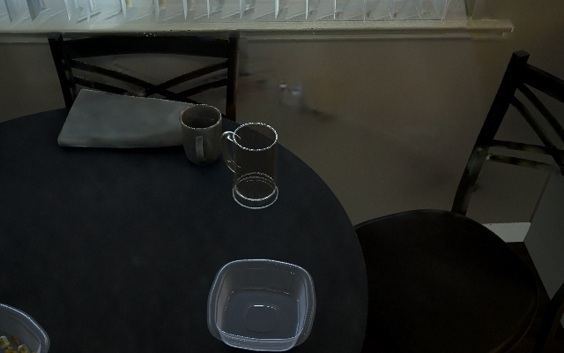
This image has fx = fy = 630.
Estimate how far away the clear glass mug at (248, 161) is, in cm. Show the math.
Actual size ≈ 17.2 cm
Edge pixels: (248, 123), (249, 208)
Apparent size = sqrt((249 - 248)^2 + (208 - 123)^2) = 85 px
Depth = focal length * actual size / apparent size = 630 * 17.2 / 85 = 127.5 cm
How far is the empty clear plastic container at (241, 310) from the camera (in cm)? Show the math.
Actual size ≈ 18.2 cm
Edge pixels: (207, 304), (316, 304)
Apparent size = 316 - 207 = 109 px
Depth = focal length * actual size / apparent size = 630 * 18.2 / 109 = 105.2 cm
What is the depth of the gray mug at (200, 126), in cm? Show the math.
Actual size ≈ 12.9 cm
Edge pixels: (198, 105), (206, 163)
Apparent size = sqrt((206 - 198)^2 + (163 - 105)^2) = 59 px
Depth = focal length * actual size / apparent size = 630 * 12.9 / 59 = 137.7 cm
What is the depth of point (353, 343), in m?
1.056
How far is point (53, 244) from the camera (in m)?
1.204
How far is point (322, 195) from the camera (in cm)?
132.2
